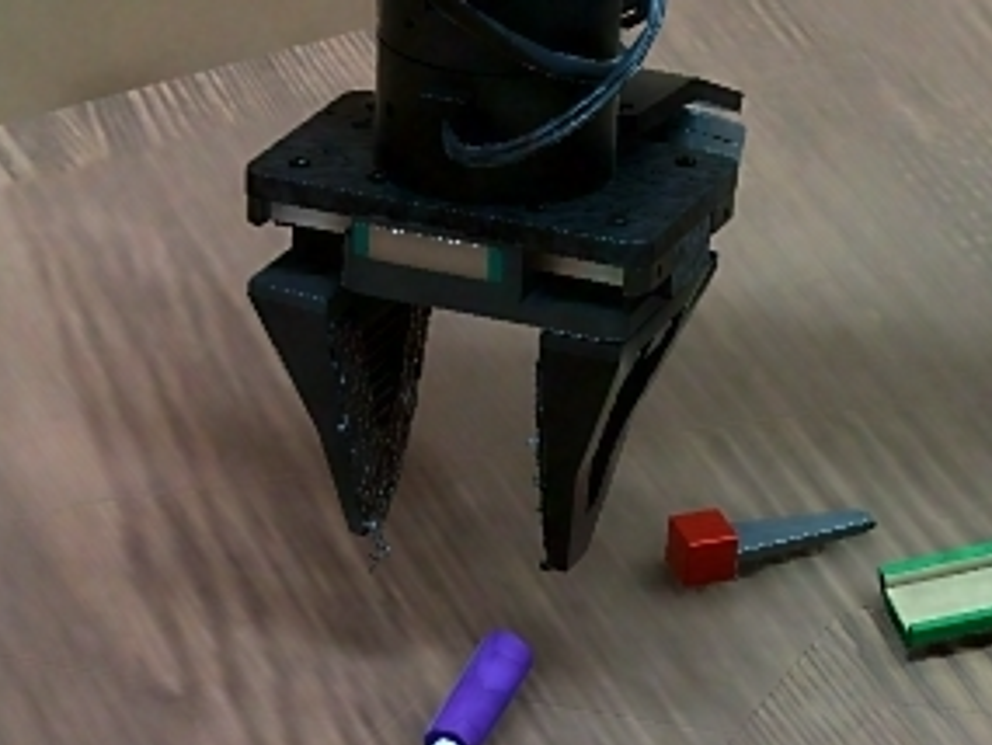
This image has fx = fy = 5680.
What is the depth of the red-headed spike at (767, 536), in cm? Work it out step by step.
Actual size ≈ 5.7 cm
Endpoints: (664, 554), (876, 519)
Size in pixels = sqrt((876 - 664)^2 + (554 - 519)^2) = 215 px
Distance = focal length * actual size / size in pixels = 5680 * 5.7 / 215 = 150.6 cm
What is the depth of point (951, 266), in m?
1.56
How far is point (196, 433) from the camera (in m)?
1.50
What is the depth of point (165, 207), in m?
1.59
